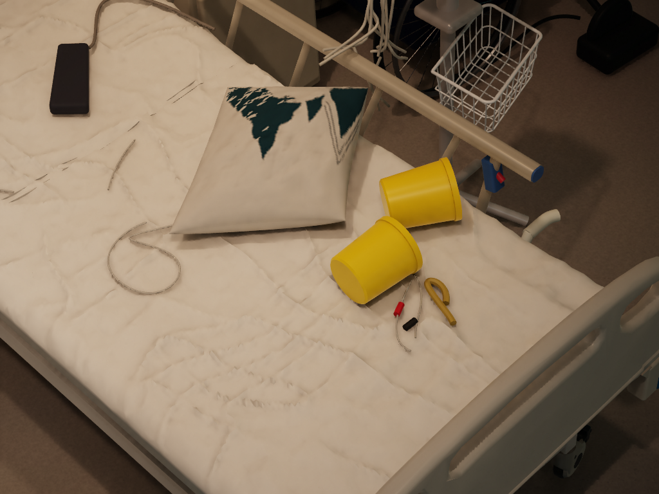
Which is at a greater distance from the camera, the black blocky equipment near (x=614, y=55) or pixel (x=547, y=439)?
The black blocky equipment near (x=614, y=55)

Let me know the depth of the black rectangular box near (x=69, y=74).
3.21 metres

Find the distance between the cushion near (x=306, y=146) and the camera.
2.88 metres

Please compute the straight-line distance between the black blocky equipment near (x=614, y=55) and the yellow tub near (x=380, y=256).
1.72 metres

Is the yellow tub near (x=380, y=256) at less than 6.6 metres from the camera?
Yep

